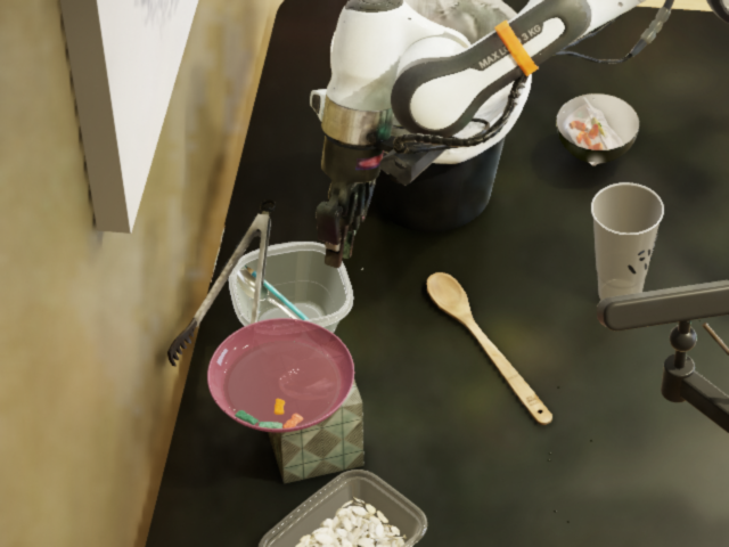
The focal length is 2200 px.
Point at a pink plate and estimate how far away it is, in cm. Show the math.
Position in the image: (285, 374)
Opposite edges: (207, 374), (354, 374)
Size in the image = 354 - 207 = 147 px
Real size ~ 18.8 cm
Depth = focal length * real size / size in the image = 2200 * 18.8 / 147 = 281.4 cm
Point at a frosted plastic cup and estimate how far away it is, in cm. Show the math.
Position in the image: (635, 213)
Opposite edges: (594, 242), (655, 237)
Size in the image = sqrt((655 - 594)**2 + (242 - 237)**2) = 61 px
Real size ~ 8.3 cm
Depth = focal length * real size / size in the image = 2200 * 8.3 / 61 = 299.3 cm
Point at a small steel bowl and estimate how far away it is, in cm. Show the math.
Position in the image: (620, 114)
Opposite edges: (557, 128), (639, 128)
Size in the image = 639 - 557 = 82 px
Real size ~ 12.0 cm
Depth = focal length * real size / size in the image = 2200 * 12.0 / 82 = 322.0 cm
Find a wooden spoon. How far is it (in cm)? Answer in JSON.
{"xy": [445, 294], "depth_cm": 307.7}
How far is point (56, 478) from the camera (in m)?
2.39
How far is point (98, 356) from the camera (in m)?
2.54
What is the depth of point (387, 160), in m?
2.69
